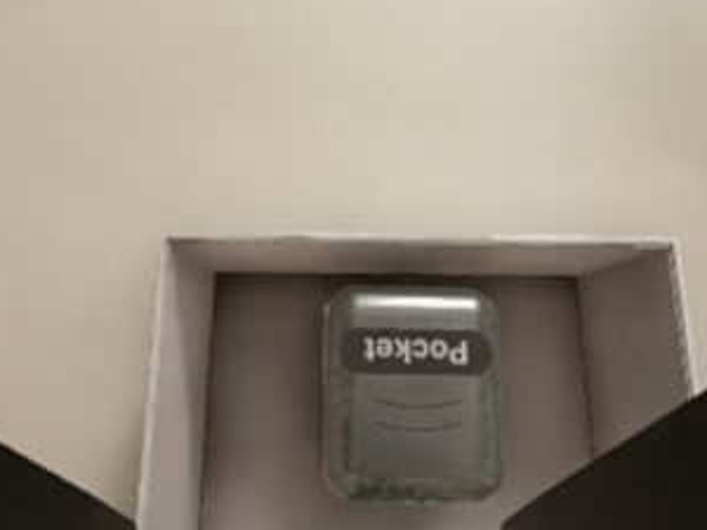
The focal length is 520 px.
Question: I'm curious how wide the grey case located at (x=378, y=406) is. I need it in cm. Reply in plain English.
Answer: The real-world width of the grey case located at (x=378, y=406) is close to 3.9 centimetres.

